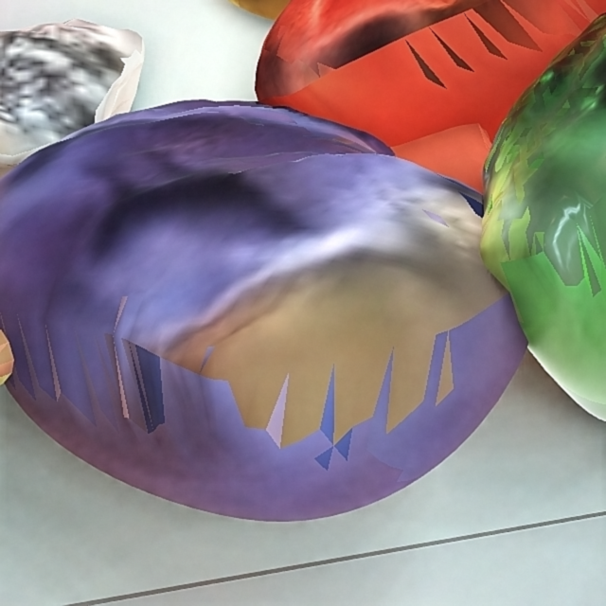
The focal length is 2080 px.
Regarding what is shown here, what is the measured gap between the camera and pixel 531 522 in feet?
1.729

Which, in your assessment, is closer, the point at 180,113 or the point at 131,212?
the point at 131,212

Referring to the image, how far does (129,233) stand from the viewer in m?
0.492

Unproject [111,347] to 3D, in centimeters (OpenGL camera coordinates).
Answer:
(-4.3, -1.0, -46.8)

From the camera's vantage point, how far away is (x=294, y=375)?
0.423 metres

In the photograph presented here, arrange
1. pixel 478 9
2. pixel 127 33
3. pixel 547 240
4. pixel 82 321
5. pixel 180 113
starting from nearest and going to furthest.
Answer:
pixel 547 240, pixel 82 321, pixel 478 9, pixel 180 113, pixel 127 33

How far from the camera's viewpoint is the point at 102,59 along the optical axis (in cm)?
61.3

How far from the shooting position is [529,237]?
44.6 cm

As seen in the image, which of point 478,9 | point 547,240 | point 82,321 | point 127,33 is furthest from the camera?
point 127,33

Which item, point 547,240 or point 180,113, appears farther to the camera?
point 180,113

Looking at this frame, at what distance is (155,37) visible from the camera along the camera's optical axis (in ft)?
2.126

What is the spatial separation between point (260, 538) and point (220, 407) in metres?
0.119

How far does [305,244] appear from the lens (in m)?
0.459

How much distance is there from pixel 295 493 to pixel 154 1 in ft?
0.870

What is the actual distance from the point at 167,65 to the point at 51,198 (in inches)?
5.05

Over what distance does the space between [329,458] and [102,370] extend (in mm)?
70

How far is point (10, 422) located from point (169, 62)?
0.134 meters

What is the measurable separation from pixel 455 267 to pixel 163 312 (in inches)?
2.59

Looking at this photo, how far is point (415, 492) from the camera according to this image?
0.537 metres

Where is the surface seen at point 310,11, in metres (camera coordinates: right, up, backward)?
(0.002, 0.080, -0.571)

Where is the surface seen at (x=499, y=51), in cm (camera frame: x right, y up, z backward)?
(5.0, 6.4, -52.9)

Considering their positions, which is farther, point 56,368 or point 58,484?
point 58,484

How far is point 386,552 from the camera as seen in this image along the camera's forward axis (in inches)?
20.80
